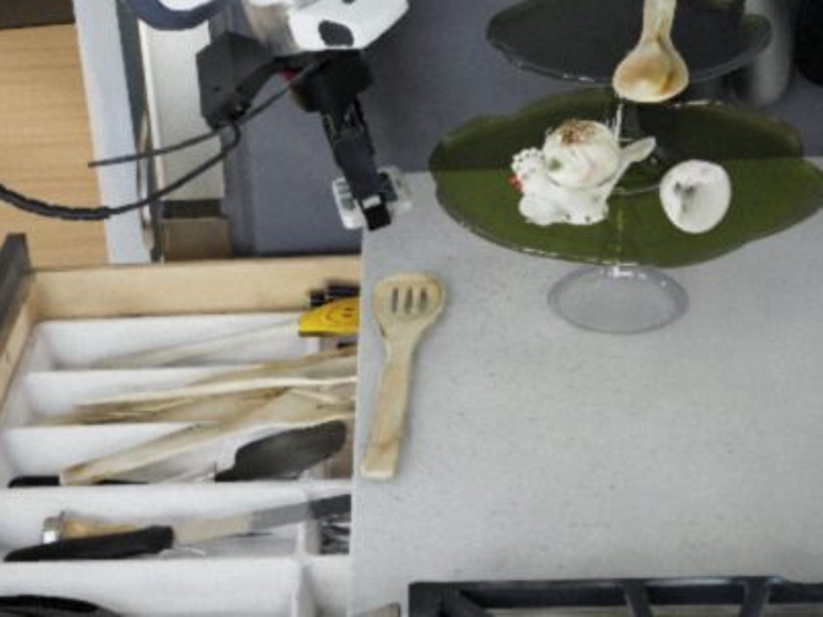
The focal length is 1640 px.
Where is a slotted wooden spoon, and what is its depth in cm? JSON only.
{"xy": [378, 458], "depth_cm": 114.7}
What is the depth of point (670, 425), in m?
1.171
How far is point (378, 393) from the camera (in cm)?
121.9
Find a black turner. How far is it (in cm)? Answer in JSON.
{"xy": [317, 446], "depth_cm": 136.7}
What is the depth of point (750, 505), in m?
1.083
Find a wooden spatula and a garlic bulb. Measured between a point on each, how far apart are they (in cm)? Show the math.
Wooden spatula: at (103, 409), depth ≈ 149.0 cm
Garlic bulb: at (593, 152), depth ≈ 117.7 cm
Gap across the image ≈ 44.0 cm
Depth gap = 149.0 − 117.7 = 31.3 cm
Distance = √(gap across the image² + depth gap²) = √(44.0² + 31.3²) = 54.0 cm
